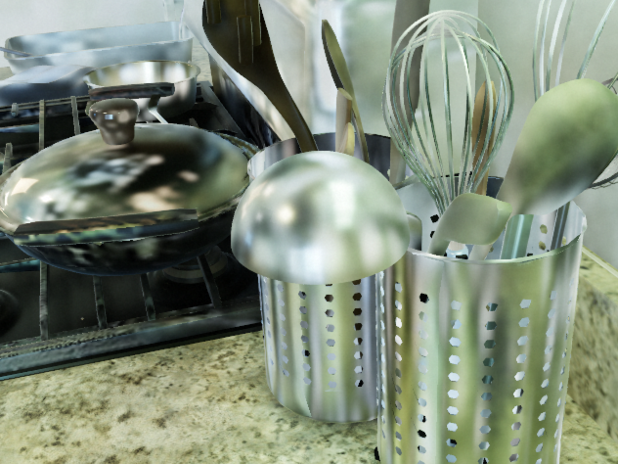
[request] Less than 1.2 m between the lens and the pasta server @ (251, 49)? Return a boolean.
[reply] True
[request] How far away from the viewer does the small whisk @ (445, 29) sit? A rough figure will do. Use a full sentence.
[reply] The depth of the small whisk @ (445, 29) is 0.44 m.
[request] Give me the depth of the serving spoon @ (569, 137). A rough figure will do. Use a full sentence.
[reply] The distance between the lens and the serving spoon @ (569, 137) is 0.35 m.
[request] The large pan @ (137, 250) — depth? A rough figure will do. Use a full sentence.
[reply] As far as I can tell, the large pan @ (137, 250) is 0.70 m from the camera.
